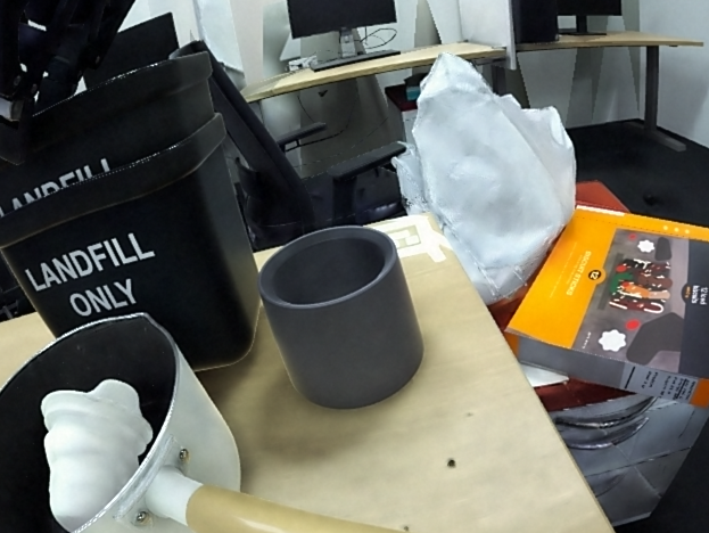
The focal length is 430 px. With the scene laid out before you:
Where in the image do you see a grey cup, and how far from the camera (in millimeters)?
(329, 303), 220 millimeters

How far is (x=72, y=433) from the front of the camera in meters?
0.194

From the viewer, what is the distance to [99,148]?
209mm

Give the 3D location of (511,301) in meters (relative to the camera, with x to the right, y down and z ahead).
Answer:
(0.220, 0.050, 0.577)

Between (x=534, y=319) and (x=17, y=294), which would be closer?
(x=534, y=319)

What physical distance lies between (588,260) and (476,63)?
1.549 metres

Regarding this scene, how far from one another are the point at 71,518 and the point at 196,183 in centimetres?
20.3

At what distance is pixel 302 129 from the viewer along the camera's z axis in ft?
5.252

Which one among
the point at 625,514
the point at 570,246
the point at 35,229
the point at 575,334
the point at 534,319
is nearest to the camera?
the point at 35,229

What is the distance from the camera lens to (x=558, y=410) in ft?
1.492

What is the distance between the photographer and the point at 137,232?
0.237 metres

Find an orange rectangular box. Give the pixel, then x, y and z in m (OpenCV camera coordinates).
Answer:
[609, 290], at (0.321, 0.034, 0.479)

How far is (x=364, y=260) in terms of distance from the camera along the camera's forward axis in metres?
0.288

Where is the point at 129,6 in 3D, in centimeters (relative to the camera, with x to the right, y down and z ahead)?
(-15.3, -15.9, 21.7)

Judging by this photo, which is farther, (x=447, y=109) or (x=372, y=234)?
(x=447, y=109)

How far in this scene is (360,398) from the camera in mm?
251

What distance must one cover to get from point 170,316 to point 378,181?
122.3 centimetres

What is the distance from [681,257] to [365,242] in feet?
1.654

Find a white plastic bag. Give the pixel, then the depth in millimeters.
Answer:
(501, 180), 543 millimeters

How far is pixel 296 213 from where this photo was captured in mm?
1171
